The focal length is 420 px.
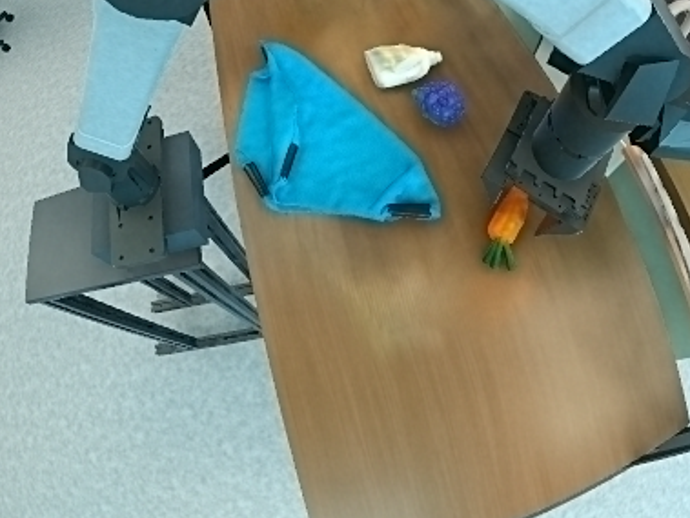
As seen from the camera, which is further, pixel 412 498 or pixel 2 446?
pixel 2 446

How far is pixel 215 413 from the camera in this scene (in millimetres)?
1082

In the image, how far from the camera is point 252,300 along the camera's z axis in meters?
1.178

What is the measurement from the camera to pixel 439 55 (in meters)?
0.489

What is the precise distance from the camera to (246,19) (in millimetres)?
545

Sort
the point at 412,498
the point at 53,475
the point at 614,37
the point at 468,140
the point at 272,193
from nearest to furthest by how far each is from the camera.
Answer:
1. the point at 614,37
2. the point at 412,498
3. the point at 272,193
4. the point at 468,140
5. the point at 53,475

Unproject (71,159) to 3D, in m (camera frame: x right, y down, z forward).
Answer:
(-0.255, -0.093, 0.328)

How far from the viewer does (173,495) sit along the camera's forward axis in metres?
1.006

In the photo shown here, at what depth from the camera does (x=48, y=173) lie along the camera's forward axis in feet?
4.386

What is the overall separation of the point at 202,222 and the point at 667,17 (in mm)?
492

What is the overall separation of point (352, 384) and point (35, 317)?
1323mm

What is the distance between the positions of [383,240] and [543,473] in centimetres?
29.8

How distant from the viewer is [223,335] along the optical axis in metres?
1.119

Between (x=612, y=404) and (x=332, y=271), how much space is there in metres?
0.341

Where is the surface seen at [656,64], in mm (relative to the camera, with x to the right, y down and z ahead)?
(159, -95, 156)

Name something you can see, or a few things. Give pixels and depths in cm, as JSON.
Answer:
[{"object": "blue cloth", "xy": [310, 149], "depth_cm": 46.1}, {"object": "white bottle", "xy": [405, 62], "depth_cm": 48.4}, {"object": "orange toy carrot", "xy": [510, 220], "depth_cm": 41.5}, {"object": "purple toy berry", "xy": [446, 106], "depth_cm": 43.8}]

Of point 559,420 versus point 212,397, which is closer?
point 559,420

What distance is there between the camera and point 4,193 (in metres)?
1.320
